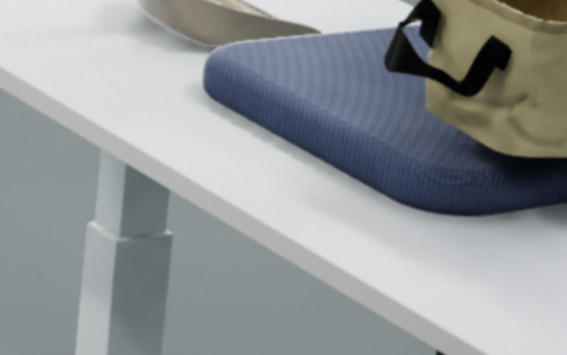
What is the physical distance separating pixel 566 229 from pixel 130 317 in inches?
33.78

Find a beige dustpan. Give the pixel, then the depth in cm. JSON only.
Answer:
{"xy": [223, 21], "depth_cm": 463.7}

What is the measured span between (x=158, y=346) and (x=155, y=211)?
0.564ft

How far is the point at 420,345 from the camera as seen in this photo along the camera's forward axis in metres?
5.884

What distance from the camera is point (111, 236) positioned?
4877mm

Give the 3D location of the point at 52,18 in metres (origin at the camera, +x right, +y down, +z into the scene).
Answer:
(-0.262, -0.180, 4.715)

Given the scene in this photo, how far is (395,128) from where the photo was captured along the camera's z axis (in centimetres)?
430.3

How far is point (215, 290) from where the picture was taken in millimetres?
6011

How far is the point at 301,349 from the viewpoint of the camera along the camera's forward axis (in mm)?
5821

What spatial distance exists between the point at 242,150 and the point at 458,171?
25.9 centimetres

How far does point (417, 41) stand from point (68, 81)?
39.9 cm

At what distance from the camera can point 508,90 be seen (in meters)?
4.120

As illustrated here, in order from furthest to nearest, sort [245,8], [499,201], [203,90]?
[245,8] → [203,90] → [499,201]

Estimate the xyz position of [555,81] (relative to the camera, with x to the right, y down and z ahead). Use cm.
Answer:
(26.8, -9.4, 410.5)

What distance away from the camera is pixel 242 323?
5897 millimetres

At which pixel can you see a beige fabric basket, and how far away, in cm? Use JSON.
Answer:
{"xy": [566, 84], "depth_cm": 411.1}

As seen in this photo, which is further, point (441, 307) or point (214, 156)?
point (214, 156)

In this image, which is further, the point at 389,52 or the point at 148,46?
the point at 148,46

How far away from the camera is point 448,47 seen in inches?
165.44
